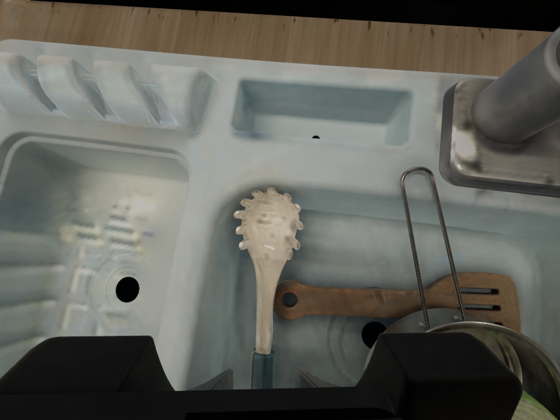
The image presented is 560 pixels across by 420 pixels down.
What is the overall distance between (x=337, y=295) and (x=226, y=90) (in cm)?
14.4

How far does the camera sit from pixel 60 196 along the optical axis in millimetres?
193

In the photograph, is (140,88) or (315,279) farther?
(315,279)

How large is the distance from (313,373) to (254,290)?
67 mm

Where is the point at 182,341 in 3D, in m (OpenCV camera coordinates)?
(-0.048, 0.065, 0.131)

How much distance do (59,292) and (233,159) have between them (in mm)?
172

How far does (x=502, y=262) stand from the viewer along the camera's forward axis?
0.582 ft

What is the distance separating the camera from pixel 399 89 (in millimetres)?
142

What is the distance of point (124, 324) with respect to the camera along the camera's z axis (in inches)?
7.44

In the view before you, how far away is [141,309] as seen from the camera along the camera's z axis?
19.0 centimetres

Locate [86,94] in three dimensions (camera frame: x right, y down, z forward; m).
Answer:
(-0.102, -0.061, 0.139)

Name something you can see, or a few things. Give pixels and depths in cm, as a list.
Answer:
- brown wooden utensil (316, 297): 17.6 cm
- white pasta spoon (269, 253): 16.0 cm

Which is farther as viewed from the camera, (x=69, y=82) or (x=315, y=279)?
(x=315, y=279)

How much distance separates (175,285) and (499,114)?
169 millimetres

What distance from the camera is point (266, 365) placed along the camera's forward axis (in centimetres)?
15.7

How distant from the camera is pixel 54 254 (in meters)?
0.195

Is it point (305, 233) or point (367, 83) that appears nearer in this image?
point (367, 83)

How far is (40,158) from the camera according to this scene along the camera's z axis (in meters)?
0.175
